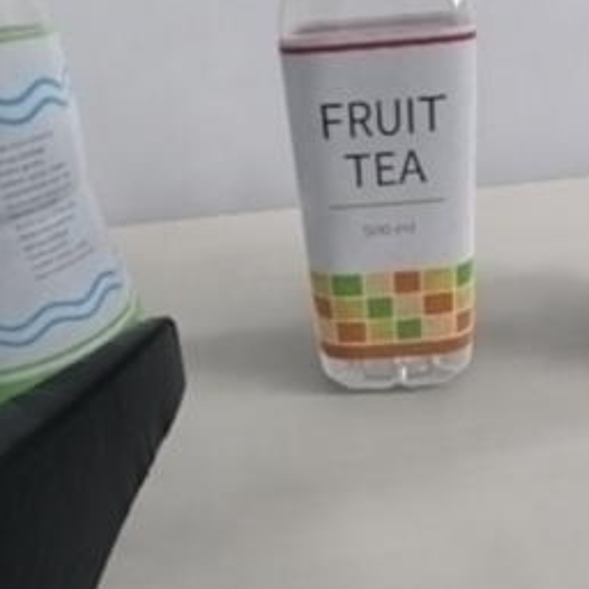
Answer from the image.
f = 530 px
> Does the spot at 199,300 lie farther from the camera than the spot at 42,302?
Yes.
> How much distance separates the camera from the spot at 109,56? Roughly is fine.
33 cm.
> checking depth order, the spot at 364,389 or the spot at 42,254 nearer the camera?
The spot at 42,254.
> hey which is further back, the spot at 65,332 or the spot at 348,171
The spot at 65,332.
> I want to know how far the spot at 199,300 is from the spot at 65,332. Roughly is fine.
11 cm.
